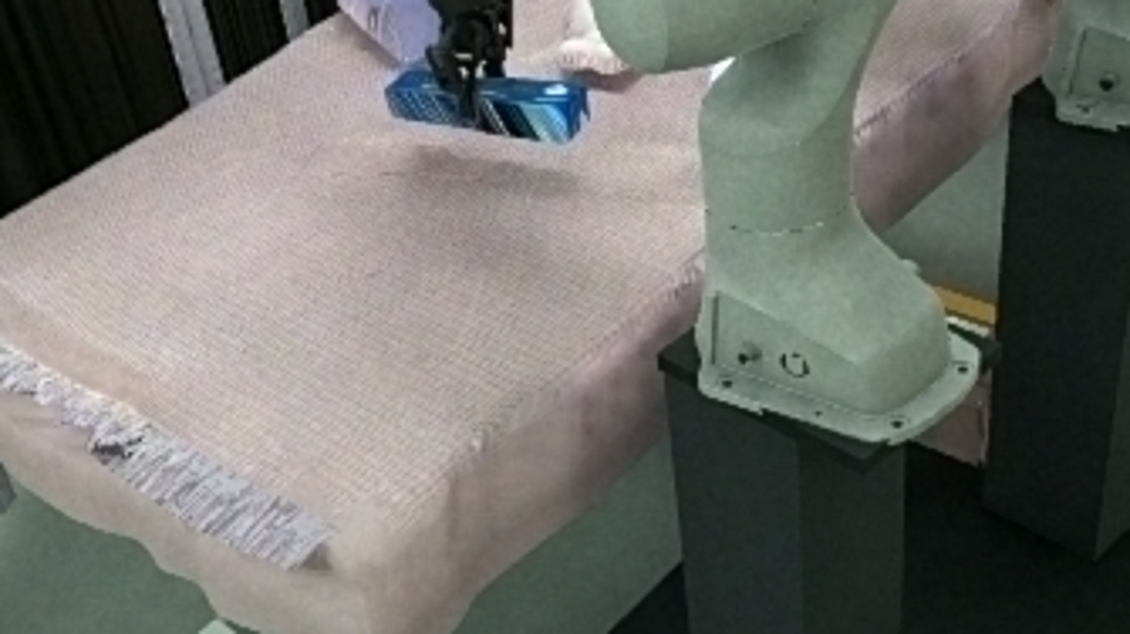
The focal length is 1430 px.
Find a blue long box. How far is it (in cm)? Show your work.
Position in the image: (521, 106)
Edge pixels: (384, 96), (589, 115)
Size in pixels = √((589 - 384)² + (115 - 96)²) = 206 px
Actual size ≈ 21.9 cm
Depth = focal length × actual size / size in pixels = 1430 × 21.9 / 206 = 152.0 cm
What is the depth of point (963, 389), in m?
1.076
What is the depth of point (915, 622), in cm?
161.7
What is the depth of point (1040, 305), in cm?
150.8
